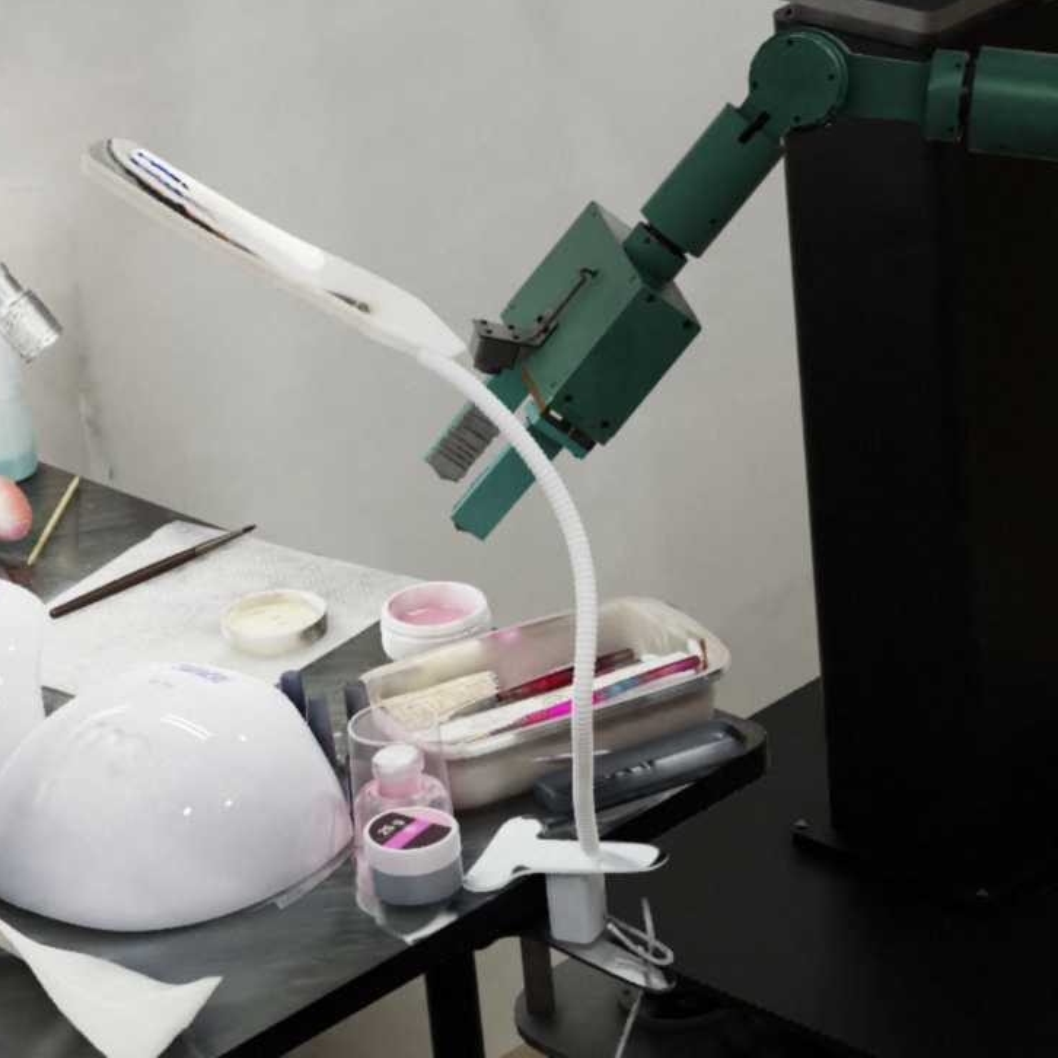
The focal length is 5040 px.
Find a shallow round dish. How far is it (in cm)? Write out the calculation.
Pixel: (281, 612)
Edges: (223, 631), (327, 614)
Apparent span = sqrt((327 - 223)^2 + (631 - 614)^2) = 105 px
True span ≈ 6.3 cm
Depth = focal length * true span / apparent span = 5040 * 6.3 / 105 = 302.4 cm
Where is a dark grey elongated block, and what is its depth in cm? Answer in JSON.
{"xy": [657, 751], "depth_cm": 278.6}
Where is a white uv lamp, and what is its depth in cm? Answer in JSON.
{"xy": [82, 809], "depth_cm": 269.8}
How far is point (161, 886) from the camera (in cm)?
267.9
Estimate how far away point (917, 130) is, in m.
3.134
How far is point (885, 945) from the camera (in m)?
3.297
